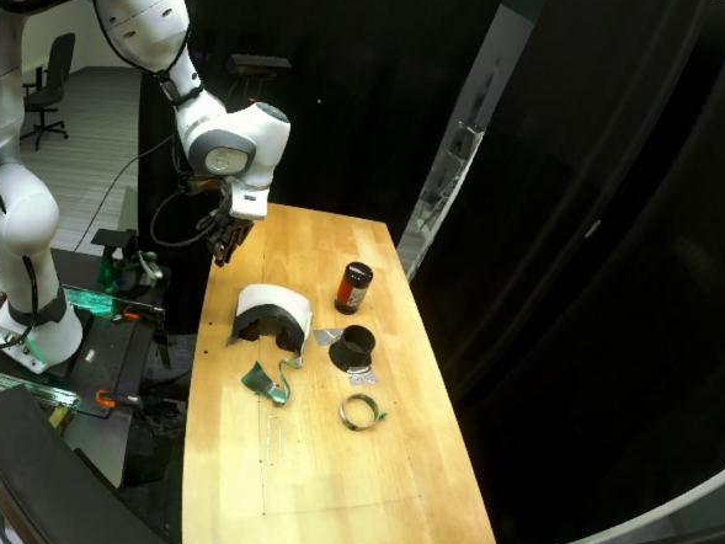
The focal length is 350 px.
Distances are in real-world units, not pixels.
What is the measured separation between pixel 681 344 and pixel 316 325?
82.9cm

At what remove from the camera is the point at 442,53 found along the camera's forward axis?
98.2 cm

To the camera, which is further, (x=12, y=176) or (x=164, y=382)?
(x=164, y=382)

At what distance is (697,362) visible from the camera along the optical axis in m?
0.439

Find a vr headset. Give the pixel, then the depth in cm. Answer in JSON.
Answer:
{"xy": [248, 300], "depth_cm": 75.4}

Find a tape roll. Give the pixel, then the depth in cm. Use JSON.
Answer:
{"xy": [341, 410], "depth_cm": 68.4}

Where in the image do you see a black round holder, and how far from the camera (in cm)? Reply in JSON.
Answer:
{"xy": [356, 364], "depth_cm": 78.2}

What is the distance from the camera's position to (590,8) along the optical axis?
0.619m

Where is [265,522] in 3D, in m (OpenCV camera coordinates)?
(-0.167, 0.427, 0.478)

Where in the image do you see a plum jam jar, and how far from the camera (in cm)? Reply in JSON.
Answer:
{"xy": [362, 275], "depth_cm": 84.7}

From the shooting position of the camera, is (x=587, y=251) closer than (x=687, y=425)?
No

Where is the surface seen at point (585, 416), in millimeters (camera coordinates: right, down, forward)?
(530, 345, 670)

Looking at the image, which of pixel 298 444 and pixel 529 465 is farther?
pixel 529 465

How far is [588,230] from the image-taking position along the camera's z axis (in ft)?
2.226

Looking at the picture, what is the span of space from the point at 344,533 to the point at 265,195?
62.5 cm

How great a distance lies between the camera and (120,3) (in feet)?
0.795

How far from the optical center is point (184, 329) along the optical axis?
1590 millimetres

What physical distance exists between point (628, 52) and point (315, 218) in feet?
3.614

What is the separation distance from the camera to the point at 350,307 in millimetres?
890

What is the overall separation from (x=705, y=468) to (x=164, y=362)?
1.248 metres

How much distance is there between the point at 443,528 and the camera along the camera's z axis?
1.806ft
